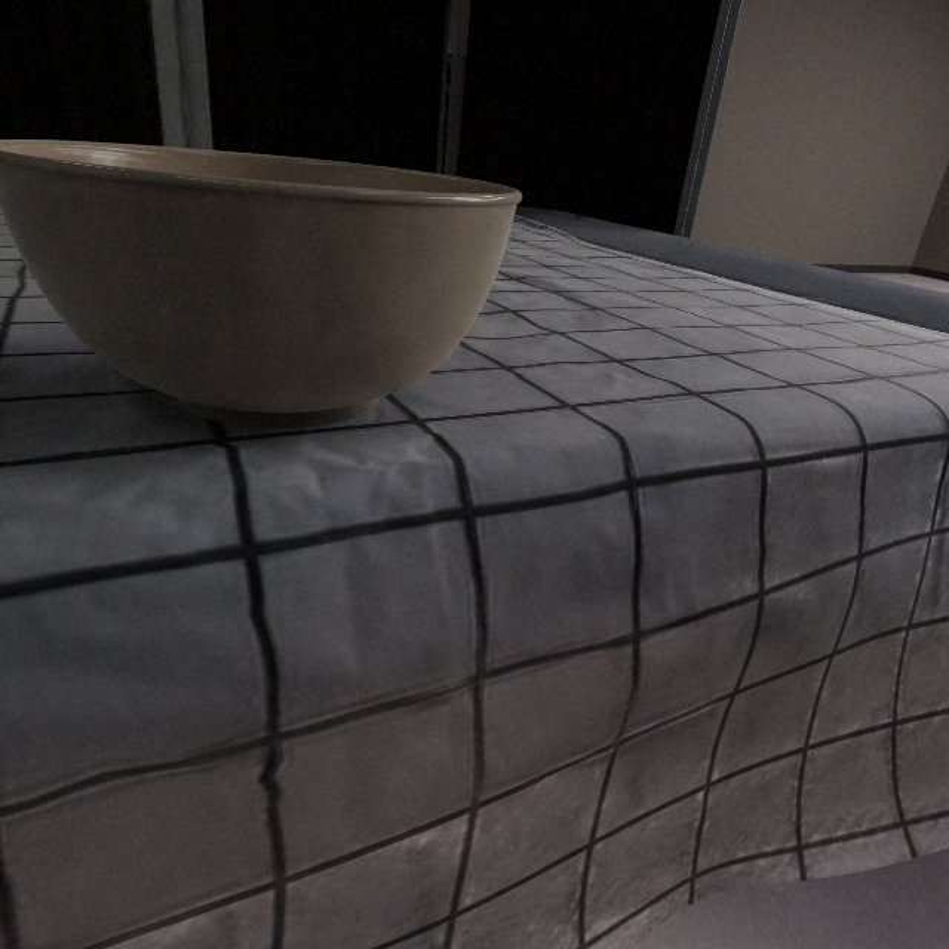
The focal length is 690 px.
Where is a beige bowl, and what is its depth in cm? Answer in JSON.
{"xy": [251, 240], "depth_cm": 11.6}
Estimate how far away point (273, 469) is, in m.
0.143
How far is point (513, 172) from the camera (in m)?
1.034
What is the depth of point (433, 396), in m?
0.193
